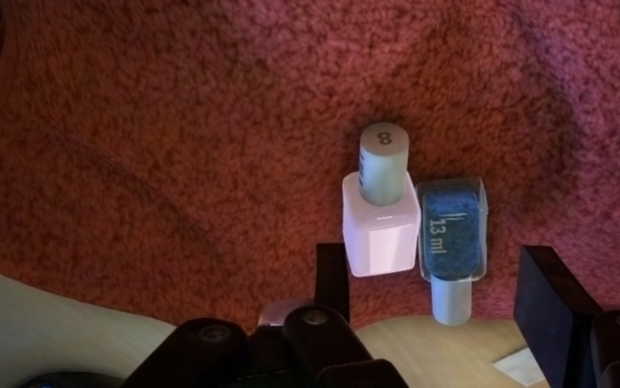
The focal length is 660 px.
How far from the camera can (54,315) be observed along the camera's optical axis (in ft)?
1.202

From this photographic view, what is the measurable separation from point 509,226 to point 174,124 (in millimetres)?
149

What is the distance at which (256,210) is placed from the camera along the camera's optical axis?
26.6 cm

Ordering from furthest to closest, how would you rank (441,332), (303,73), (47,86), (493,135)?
(441,332), (493,135), (47,86), (303,73)

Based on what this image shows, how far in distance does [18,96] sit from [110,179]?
0.146 ft

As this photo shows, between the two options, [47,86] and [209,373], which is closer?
[209,373]

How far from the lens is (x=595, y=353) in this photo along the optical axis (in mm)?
118

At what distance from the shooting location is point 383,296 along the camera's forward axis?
320 mm

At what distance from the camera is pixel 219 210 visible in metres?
0.261

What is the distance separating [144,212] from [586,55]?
0.171 meters

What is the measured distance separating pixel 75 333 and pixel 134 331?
0.035m

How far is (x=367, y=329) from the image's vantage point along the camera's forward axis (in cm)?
36.9

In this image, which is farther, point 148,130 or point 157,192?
point 157,192

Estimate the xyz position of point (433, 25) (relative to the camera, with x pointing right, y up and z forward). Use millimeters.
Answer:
(37, 51, 198)

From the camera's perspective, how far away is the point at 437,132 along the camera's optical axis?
0.828 feet

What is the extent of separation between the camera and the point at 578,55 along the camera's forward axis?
204 millimetres

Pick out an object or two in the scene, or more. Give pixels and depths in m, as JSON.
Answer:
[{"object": "pink nail polish bottle", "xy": [382, 250], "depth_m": 0.261}, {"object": "blue nail polish bottle", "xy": [446, 259], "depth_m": 0.270}]

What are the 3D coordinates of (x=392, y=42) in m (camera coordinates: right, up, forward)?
(0.025, 0.046, 0.201)
